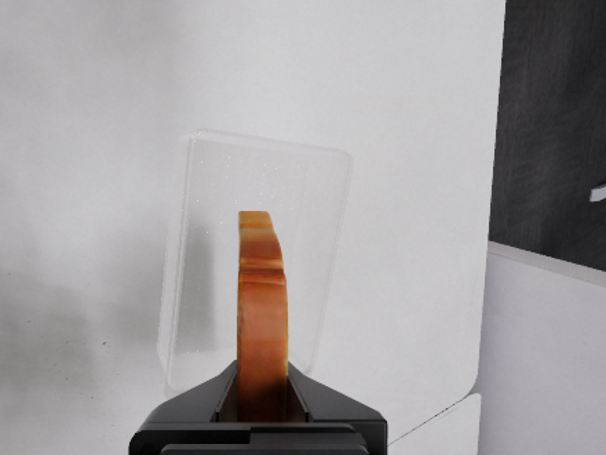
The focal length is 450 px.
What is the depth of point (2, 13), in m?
0.256
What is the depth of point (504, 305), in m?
0.566
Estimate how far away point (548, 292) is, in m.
0.509
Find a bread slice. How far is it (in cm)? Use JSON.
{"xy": [263, 357], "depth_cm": 17.0}
